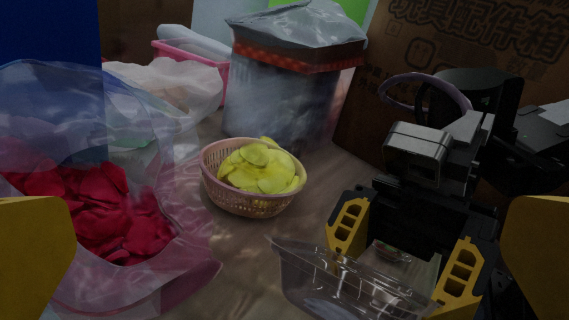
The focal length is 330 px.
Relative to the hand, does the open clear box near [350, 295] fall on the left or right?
right
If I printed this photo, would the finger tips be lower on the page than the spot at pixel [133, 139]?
yes
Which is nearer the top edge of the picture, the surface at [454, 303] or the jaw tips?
the jaw tips
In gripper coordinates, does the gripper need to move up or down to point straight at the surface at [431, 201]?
down
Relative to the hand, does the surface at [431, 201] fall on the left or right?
right
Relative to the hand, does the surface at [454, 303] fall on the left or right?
right
